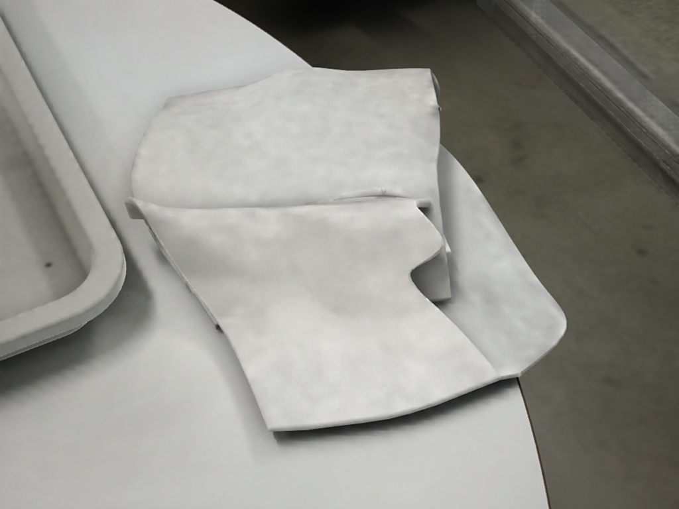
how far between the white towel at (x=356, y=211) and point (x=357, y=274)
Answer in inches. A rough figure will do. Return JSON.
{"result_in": 1}
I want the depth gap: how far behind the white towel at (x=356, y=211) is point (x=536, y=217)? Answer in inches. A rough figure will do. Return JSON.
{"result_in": 43}
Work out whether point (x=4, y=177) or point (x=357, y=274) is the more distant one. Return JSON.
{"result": "point (x=4, y=177)"}
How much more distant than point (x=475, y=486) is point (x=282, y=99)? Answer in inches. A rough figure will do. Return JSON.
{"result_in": 4}
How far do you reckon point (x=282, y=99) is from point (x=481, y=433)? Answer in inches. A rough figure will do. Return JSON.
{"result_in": 8}
